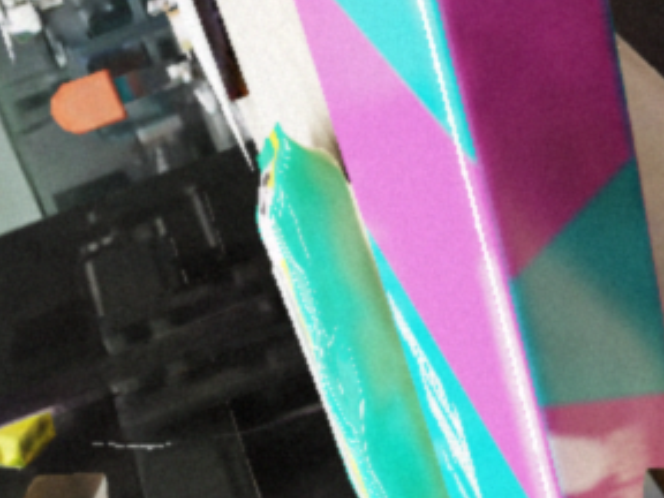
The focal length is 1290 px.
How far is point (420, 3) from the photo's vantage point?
0.182 metres

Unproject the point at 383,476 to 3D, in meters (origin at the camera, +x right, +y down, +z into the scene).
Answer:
(0.024, 0.106, 0.597)

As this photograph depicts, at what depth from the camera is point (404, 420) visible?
0.592 meters

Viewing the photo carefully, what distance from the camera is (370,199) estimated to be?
1.069ft

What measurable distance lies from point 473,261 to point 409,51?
1.43 inches

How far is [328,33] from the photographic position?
0.287m

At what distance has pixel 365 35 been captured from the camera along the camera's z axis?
0.238 meters

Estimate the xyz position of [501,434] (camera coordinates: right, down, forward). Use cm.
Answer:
(3.3, 3.6, 25.3)

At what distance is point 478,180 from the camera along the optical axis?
0.186 meters

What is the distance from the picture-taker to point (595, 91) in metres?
0.183

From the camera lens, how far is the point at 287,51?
67.2cm

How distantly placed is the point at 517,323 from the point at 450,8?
0.170 feet

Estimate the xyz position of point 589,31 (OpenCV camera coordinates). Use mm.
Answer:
(35, -30, 179)

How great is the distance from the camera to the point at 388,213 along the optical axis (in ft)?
0.983

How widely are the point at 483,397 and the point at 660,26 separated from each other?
4.69 inches
